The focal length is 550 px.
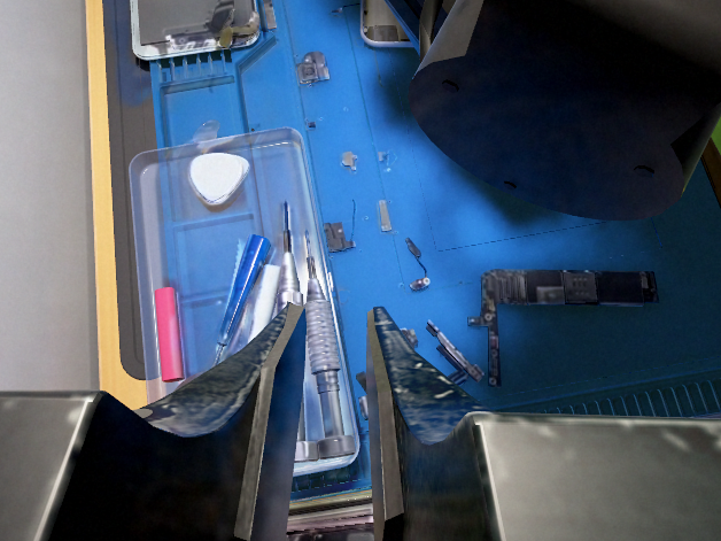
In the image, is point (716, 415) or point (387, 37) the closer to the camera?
point (716, 415)

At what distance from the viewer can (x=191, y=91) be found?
32.3 centimetres

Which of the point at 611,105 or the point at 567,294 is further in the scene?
the point at 567,294

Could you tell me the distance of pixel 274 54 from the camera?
0.331 meters

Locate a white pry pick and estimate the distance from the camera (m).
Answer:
(208, 178), 0.293 m

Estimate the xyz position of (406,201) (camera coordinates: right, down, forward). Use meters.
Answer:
(0.026, -0.038, 0.305)

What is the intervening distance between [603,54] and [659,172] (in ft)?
0.100

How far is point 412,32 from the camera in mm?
225

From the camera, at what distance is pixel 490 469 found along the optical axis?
33 millimetres

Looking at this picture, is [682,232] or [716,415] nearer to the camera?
[716,415]

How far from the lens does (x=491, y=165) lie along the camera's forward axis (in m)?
0.130

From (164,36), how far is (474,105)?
271 millimetres

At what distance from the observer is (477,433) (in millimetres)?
35

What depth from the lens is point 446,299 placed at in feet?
0.948

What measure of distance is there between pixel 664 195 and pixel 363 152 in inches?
8.74

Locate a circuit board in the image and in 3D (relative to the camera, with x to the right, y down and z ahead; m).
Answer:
(548,281), at (0.097, 0.006, 0.287)

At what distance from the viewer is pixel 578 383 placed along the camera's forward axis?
27.5cm

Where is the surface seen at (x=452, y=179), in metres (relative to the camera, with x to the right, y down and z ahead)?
(0.051, -0.051, 0.308)

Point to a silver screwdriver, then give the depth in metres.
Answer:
[317,348], 0.256 metres
